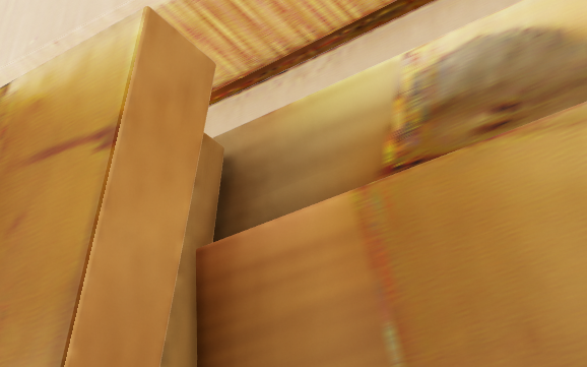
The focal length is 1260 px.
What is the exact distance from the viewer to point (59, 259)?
0.39m

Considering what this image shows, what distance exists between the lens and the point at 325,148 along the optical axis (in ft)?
1.53

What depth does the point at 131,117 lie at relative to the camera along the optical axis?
40.9cm

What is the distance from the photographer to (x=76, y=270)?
0.38m

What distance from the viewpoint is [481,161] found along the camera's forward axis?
39.6 cm

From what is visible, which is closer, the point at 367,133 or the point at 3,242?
the point at 3,242

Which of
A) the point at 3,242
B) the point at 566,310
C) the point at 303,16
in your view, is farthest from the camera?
the point at 303,16

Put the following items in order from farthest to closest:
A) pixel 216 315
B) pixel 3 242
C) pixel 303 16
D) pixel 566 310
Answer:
pixel 303 16 > pixel 216 315 > pixel 3 242 > pixel 566 310

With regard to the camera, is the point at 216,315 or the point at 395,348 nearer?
the point at 395,348

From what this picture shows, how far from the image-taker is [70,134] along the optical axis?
42.1 centimetres

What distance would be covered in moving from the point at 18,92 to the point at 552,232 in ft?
0.67

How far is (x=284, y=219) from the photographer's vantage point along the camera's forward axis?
0.44m

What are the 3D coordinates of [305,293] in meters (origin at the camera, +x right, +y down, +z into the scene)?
(0.004, 0.037, 0.427)

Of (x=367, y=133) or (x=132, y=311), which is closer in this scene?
(x=132, y=311)

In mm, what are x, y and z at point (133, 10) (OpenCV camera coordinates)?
(-109, -117, 854)

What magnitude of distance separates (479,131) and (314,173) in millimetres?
72

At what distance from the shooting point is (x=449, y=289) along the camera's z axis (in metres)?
0.39

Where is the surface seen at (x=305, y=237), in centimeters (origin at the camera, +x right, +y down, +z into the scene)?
(0.4, 1.8, 43.4)

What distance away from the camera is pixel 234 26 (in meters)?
0.85

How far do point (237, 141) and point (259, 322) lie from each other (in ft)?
0.32

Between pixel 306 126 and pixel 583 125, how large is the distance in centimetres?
13.4

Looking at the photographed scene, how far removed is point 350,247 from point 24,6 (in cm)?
59.7

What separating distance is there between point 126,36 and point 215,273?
3.63 inches
